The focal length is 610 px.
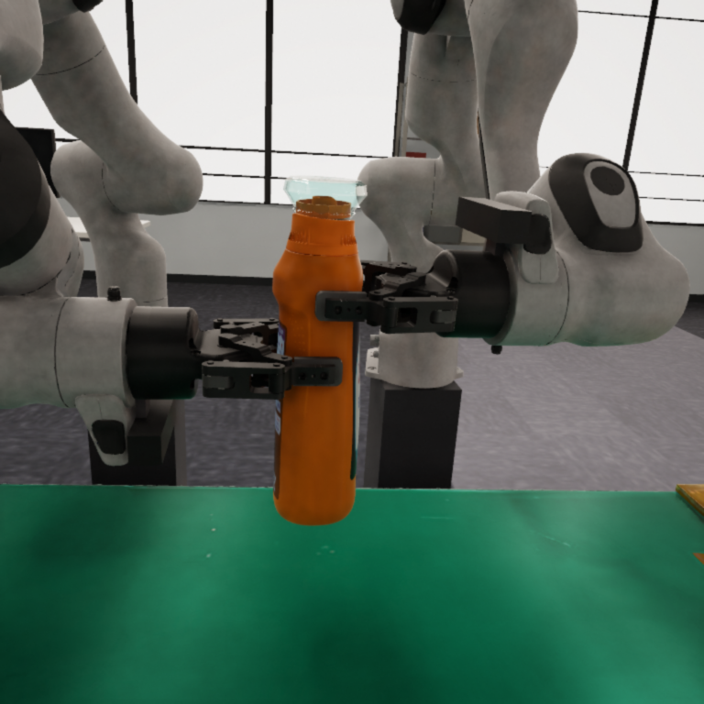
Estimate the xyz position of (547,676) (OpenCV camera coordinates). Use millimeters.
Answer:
(165, 274, 513)

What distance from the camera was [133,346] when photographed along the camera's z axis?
45.4 centimetres

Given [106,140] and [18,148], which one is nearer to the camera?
[18,148]

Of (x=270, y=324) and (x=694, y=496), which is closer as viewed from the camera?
(x=270, y=324)

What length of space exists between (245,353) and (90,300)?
4.95 inches

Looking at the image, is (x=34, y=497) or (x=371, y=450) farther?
(x=371, y=450)

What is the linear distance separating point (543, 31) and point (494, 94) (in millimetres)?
74

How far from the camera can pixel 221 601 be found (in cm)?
57.6

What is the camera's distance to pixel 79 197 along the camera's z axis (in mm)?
942

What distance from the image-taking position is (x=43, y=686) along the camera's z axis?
0.476 m

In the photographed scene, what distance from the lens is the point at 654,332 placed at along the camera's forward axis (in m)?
0.532

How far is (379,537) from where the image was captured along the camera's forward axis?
68.9 cm

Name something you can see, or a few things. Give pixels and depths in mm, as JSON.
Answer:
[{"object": "orange bottle", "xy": [315, 463], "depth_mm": 500}]

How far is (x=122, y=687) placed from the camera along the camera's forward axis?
1.570 feet

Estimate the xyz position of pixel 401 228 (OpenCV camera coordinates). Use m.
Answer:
(0.082, -0.205, 1.011)

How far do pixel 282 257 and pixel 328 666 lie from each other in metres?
0.342

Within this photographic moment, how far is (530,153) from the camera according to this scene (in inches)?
26.79

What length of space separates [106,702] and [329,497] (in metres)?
0.228
